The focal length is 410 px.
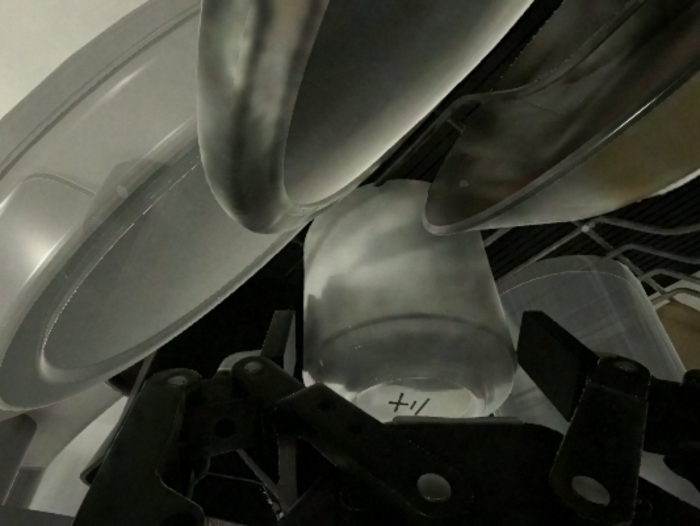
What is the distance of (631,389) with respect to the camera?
0.344 feet

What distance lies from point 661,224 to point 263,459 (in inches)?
11.82

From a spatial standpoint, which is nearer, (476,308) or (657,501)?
(657,501)

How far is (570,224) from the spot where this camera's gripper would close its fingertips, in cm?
17.4

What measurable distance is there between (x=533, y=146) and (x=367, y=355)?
0.092 metres

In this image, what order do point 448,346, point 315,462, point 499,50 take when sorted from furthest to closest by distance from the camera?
point 499,50, point 448,346, point 315,462

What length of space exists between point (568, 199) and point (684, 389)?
7.3 centimetres

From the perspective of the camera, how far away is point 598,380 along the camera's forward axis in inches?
4.27

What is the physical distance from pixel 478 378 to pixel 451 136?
0.142 meters

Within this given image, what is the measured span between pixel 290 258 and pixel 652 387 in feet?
0.716

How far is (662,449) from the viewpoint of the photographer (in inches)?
4.37

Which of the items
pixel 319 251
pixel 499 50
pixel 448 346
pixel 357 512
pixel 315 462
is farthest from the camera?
pixel 499 50

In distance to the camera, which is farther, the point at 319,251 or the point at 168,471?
the point at 319,251

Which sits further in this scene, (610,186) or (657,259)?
(657,259)

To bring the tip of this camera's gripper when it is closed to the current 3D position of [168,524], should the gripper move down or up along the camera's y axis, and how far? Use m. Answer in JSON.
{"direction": "down", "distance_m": 0.017}

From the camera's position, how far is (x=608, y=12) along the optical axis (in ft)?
0.455

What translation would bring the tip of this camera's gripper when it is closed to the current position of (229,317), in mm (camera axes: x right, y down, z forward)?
(-78, 1, 20)

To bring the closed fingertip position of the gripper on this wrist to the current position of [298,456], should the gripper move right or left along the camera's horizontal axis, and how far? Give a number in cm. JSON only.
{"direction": "left", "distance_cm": 3.1}

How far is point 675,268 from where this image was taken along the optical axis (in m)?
0.318

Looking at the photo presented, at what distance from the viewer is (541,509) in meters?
0.073

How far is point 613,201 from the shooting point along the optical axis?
0.277 feet

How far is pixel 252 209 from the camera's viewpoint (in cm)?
6.8

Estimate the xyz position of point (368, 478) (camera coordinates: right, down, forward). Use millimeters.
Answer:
(3, 38, 72)

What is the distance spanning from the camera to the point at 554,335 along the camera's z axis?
136mm

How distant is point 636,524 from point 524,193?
59 millimetres

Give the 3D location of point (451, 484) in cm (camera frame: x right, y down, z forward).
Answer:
(1.7, 3.7, 6.9)

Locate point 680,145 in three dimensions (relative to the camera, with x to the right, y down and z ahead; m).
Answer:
(0.052, -0.019, 0.068)
